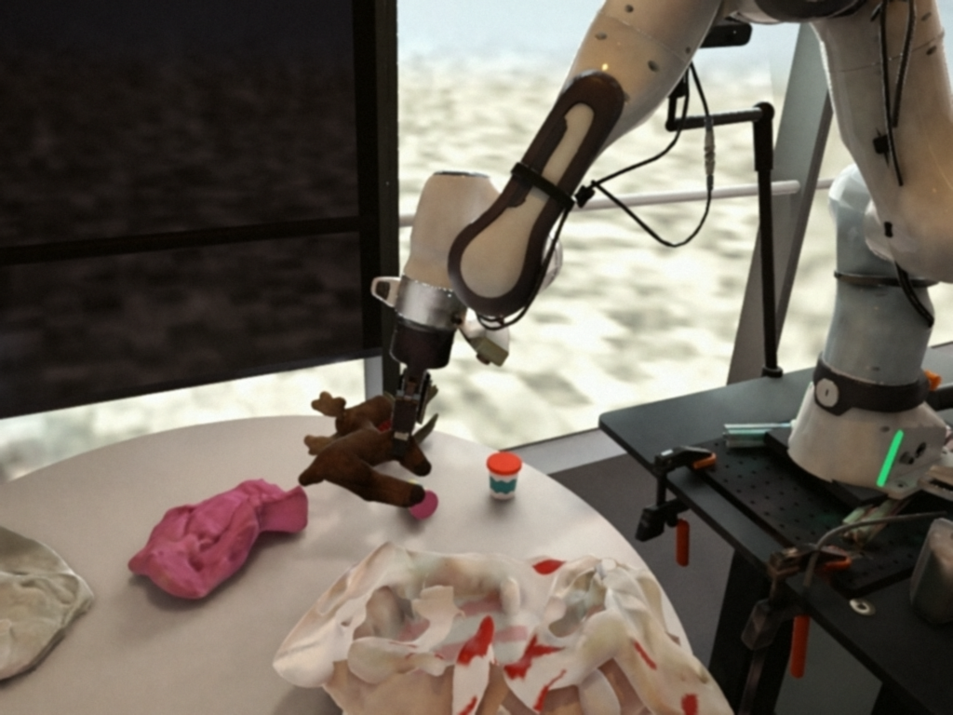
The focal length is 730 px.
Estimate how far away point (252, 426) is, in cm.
123.0
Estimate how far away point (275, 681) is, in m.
0.773
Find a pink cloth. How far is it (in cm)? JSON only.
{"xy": [183, 535], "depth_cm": 90.2}
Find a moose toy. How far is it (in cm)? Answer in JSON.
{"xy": [355, 444], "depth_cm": 89.9}
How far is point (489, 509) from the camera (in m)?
1.050
